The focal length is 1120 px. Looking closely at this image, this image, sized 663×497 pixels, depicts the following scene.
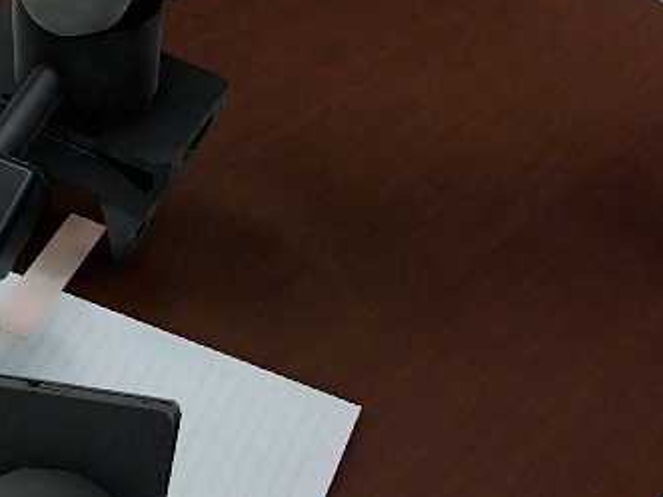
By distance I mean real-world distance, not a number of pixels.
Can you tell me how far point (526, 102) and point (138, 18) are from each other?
31.8 cm

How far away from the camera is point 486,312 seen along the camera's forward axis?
57.5 centimetres

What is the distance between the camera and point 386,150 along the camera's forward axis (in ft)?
2.11

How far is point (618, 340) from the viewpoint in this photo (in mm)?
579

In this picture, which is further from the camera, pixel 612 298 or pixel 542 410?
pixel 612 298

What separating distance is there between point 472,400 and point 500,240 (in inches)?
4.40

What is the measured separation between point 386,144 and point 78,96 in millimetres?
230

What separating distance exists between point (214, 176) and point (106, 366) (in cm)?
13.8

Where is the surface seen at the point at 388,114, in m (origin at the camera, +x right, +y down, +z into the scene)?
(0.034, -0.079, 0.664)

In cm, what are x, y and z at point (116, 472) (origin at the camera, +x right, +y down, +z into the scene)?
(-6.5, 6.9, 34.8)

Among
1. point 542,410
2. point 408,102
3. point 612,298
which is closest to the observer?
point 542,410

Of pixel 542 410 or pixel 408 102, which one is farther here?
pixel 408 102

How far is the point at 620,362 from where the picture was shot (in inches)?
22.39

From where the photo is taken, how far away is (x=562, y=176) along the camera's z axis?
0.66m

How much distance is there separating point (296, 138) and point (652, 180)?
0.715ft

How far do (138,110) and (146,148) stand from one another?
2.2 cm

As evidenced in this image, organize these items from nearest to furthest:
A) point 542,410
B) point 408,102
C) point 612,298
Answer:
1. point 542,410
2. point 612,298
3. point 408,102

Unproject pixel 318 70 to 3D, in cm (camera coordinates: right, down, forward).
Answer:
(-0.7, -10.6, 67.8)

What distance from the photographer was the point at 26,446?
0.34 m

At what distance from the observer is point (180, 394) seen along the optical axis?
0.50m

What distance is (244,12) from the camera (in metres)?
0.70

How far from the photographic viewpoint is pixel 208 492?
47.3 cm
